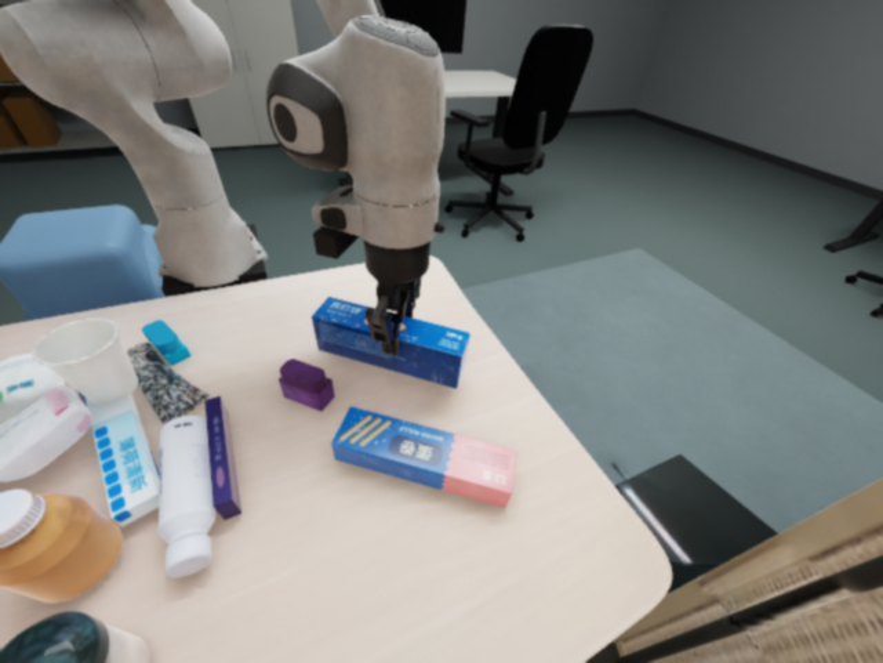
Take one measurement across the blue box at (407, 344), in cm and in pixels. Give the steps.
Physical size: about 22.0 cm
Edges: (312, 318), (466, 361)
Size in the image = sqrt((466 - 312)^2 + (361 - 318)^2) = 160 px
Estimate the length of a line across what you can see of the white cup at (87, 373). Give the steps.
Physical size: about 10.2 cm
Edges: (68, 323), (99, 404)
Size in the image = sqrt((99 - 68)^2 + (404 - 323)^2) = 87 px
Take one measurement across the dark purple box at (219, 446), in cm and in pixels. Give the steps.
Physical size: about 14.8 cm
Edges: (213, 398), (229, 518)
Size in the image = sqrt((229 - 213)^2 + (518 - 398)^2) = 121 px
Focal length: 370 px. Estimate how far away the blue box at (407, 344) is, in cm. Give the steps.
Distance = focal length * physical size / size in the image = 370 * 22.0 / 160 = 50.9 cm
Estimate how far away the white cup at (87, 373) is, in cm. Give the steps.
Distance = focal length * physical size / size in the image = 370 * 10.2 / 87 = 43.4 cm
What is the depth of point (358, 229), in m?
0.384
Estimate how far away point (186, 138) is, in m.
0.562
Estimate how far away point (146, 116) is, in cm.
50.3
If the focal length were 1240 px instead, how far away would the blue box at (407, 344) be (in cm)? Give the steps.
Distance = focal length * physical size / size in the image = 1240 * 22.0 / 160 = 170.5 cm
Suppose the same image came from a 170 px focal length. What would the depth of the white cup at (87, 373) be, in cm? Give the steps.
Distance = focal length * physical size / size in the image = 170 * 10.2 / 87 = 19.9 cm
